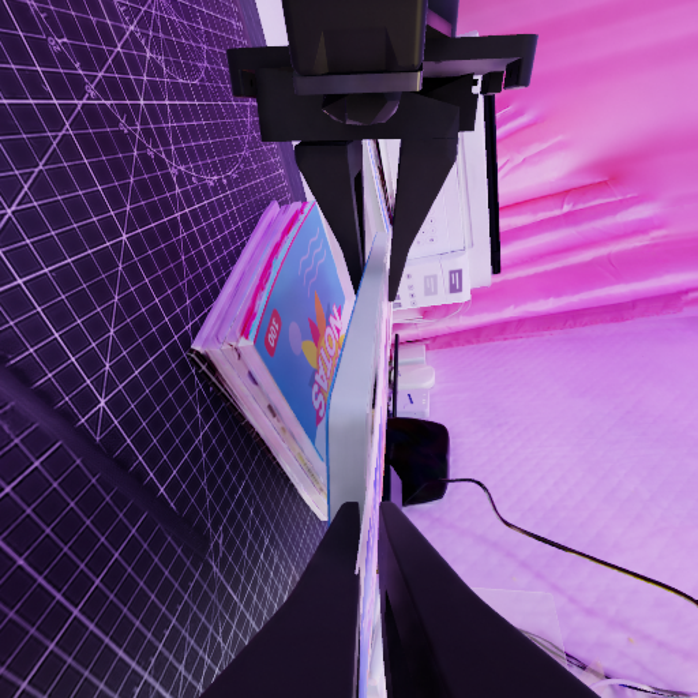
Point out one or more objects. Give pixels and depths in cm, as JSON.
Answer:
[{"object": "colourful notebook", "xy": [256, 387], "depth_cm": 21.7}]

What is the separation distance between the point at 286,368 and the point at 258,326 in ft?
0.133

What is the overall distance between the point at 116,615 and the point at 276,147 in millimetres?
328

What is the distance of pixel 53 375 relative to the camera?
0.131 meters

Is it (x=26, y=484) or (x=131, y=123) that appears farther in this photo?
(x=131, y=123)

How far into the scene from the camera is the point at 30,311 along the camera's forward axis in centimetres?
12.6

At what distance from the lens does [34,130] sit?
0.133m

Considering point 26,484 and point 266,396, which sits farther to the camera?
point 266,396

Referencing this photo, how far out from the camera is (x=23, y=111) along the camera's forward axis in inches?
5.10

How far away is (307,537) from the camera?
316 millimetres

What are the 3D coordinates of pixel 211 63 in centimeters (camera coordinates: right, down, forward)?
(-8.6, -18.0, 24.4)

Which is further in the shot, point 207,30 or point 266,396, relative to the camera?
point 207,30

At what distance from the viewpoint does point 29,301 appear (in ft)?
0.413

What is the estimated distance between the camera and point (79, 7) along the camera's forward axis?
0.506 ft

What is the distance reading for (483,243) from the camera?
0.652 meters

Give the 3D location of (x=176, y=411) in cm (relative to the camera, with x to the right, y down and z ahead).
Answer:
(-8.3, 3.0, 18.5)

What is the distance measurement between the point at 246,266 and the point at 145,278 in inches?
3.17

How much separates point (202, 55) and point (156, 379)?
0.201 metres
